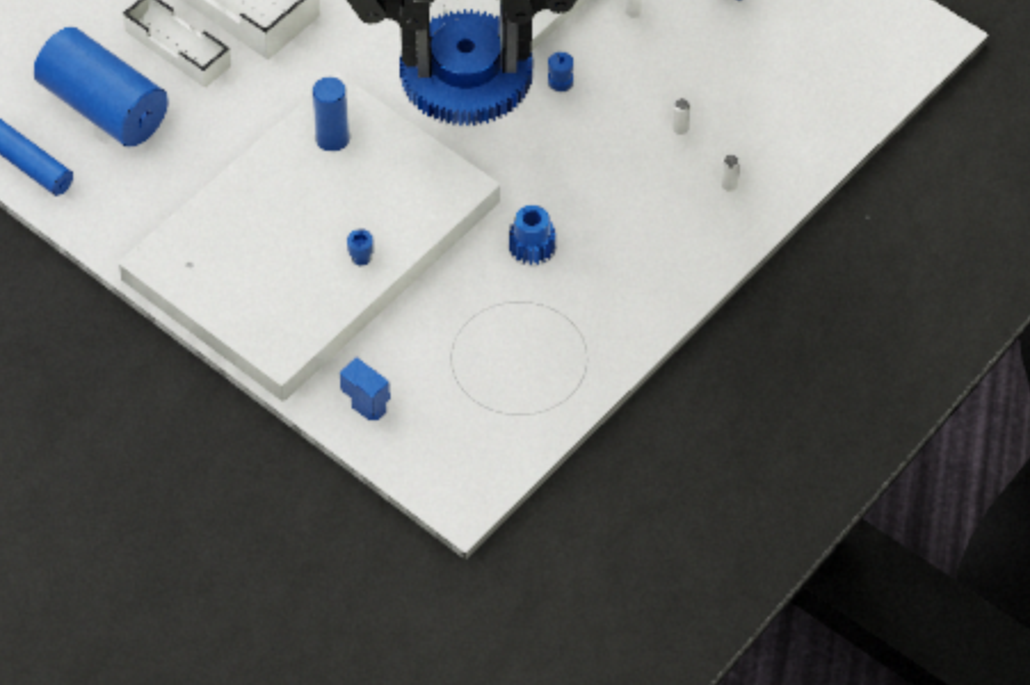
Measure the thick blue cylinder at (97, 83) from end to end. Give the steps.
True size ~ 6.7 cm
Edge pixels: (43, 44), (157, 127)
Size in pixels = sqrt((157 - 43)**2 + (127 - 44)**2) = 141 px
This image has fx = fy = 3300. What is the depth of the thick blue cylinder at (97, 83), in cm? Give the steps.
Depth = focal length * true size / size in pixels = 3300 * 6.7 / 141 = 156.8 cm
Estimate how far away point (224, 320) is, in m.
1.49
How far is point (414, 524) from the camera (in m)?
1.44
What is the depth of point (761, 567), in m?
1.43
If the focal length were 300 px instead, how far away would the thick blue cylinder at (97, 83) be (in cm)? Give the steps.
Depth = focal length * true size / size in pixels = 300 * 6.7 / 141 = 14.3 cm
